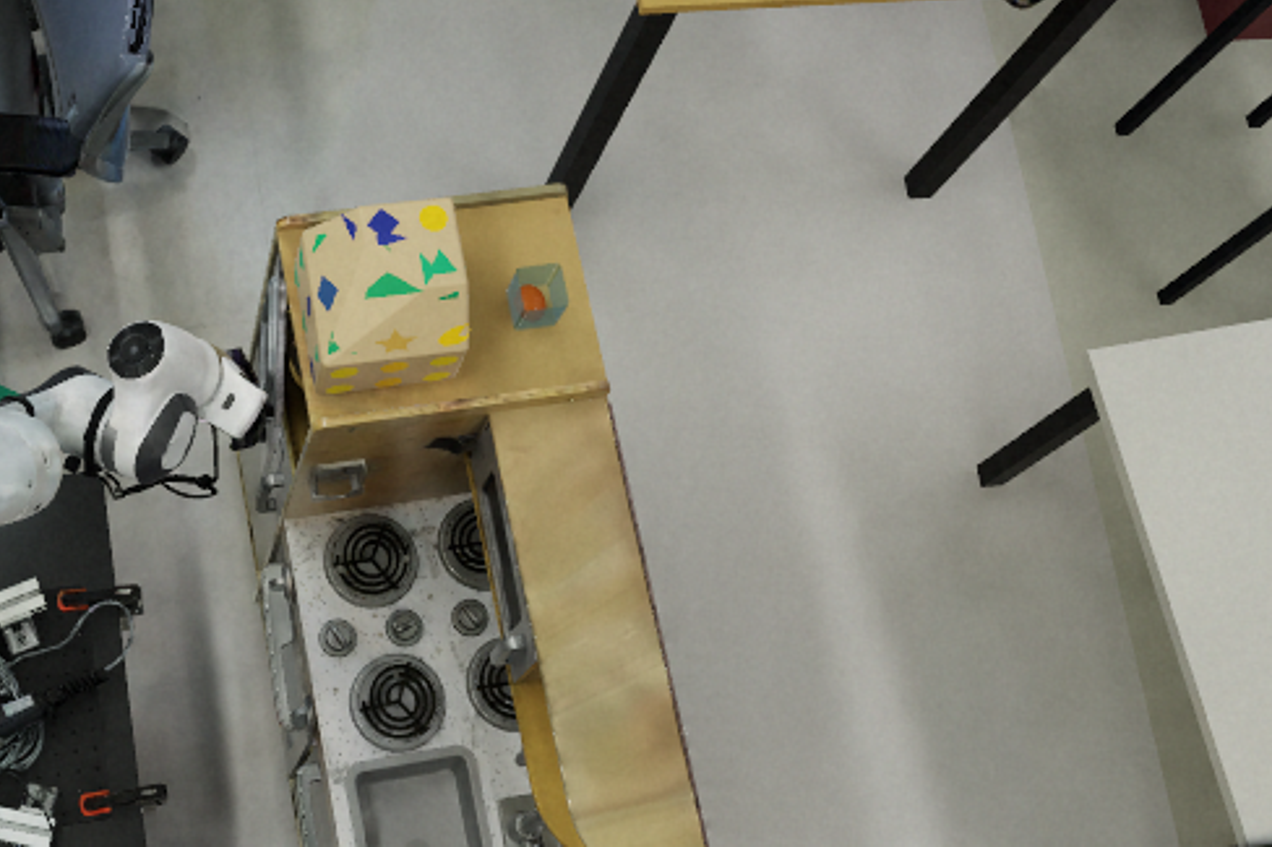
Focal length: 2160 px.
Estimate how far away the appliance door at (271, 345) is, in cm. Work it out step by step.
Actual size ≈ 26.6 cm
Edges: (268, 468), (274, 266)
Size in pixels = sqrt((274 - 268)^2 + (468 - 266)^2) = 202 px
Depth = focal length * actual size / size in pixels = 2160 * 26.6 / 202 = 284.4 cm
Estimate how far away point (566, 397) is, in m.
2.72
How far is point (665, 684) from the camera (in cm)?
263.1
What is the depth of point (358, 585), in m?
3.04
